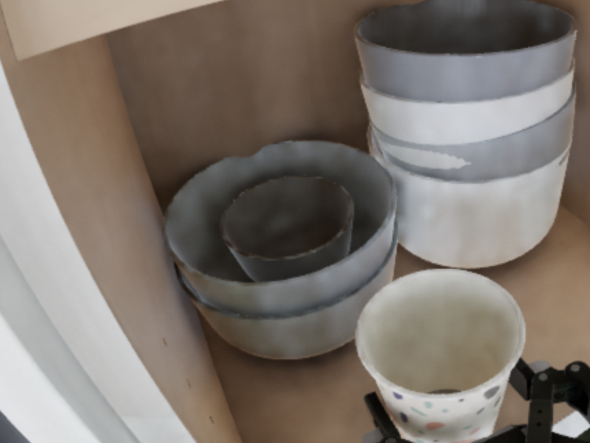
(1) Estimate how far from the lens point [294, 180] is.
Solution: around 46.8 cm
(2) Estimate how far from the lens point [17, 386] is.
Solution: around 12.8 cm
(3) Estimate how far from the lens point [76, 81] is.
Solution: around 21.1 cm
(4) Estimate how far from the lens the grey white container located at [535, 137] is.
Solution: around 35.6 cm
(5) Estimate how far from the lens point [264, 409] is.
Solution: around 38.8 cm
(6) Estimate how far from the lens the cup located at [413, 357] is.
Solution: around 34.1 cm
